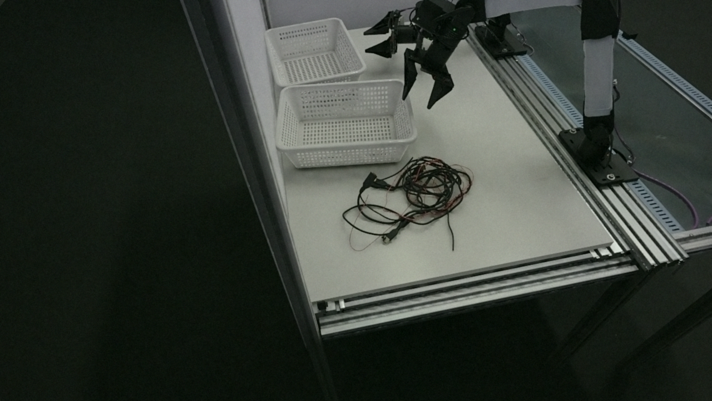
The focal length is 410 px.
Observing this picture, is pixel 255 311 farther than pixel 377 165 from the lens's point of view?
Yes

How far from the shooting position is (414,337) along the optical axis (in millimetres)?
1563

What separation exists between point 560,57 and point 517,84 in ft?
0.82

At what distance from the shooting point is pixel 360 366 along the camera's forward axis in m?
1.50

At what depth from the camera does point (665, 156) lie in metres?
1.08

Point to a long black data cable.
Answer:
(386, 240)

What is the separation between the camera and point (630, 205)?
971 mm

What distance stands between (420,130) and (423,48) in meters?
0.24

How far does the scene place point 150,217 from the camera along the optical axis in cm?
201.1

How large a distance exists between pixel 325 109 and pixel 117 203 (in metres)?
1.42

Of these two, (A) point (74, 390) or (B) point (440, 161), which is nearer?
(B) point (440, 161)

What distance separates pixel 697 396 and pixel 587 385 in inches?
13.94

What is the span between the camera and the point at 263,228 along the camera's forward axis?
53.6 centimetres

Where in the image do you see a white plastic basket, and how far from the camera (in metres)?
(395, 146), 1.023 metres

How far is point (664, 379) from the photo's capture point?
1.43m

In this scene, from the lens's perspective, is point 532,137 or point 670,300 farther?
point 670,300

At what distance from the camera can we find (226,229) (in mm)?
1940

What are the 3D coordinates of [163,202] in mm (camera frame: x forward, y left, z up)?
(2072, 975, -10)

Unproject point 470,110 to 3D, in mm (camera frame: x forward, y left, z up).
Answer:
(1230, -343, 270)
